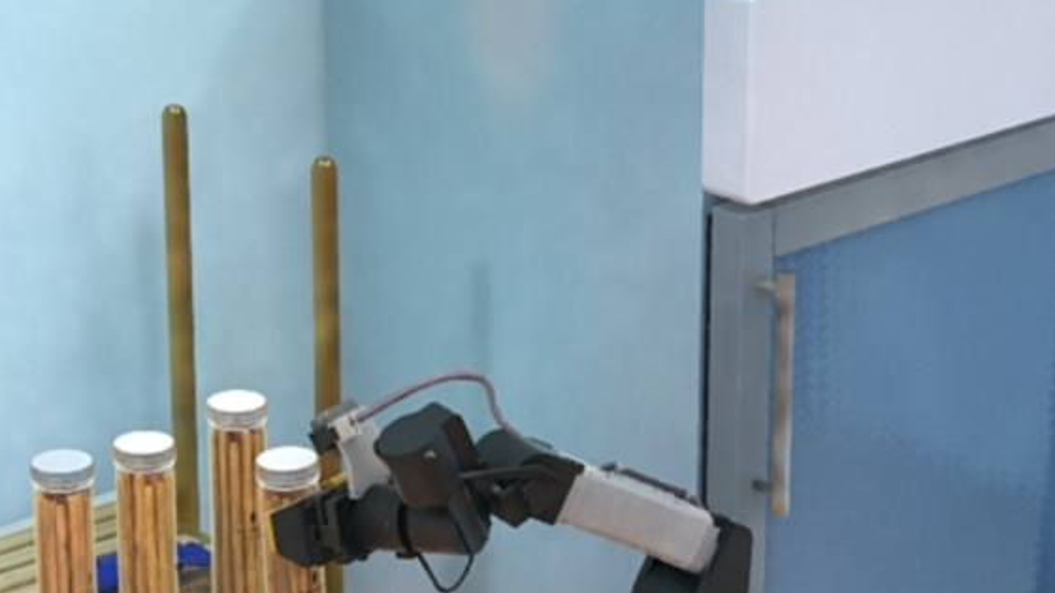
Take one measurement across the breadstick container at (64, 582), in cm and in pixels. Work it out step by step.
True size ≈ 5.2 cm
Edges: (36, 581), (96, 579)
Size in the image = √((96 − 36)² + (581 − 579)²) = 60 px
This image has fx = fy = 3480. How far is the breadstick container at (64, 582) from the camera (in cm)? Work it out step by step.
Depth = focal length × true size ÷ size in the image = 3480 × 5.2 ÷ 60 = 301.6 cm
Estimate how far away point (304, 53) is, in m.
3.543
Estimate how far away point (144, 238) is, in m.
3.468
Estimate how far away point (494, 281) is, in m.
3.434
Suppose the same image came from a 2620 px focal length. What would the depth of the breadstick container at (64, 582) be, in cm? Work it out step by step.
Depth = focal length × true size ÷ size in the image = 2620 × 5.2 ÷ 60 = 227.1 cm
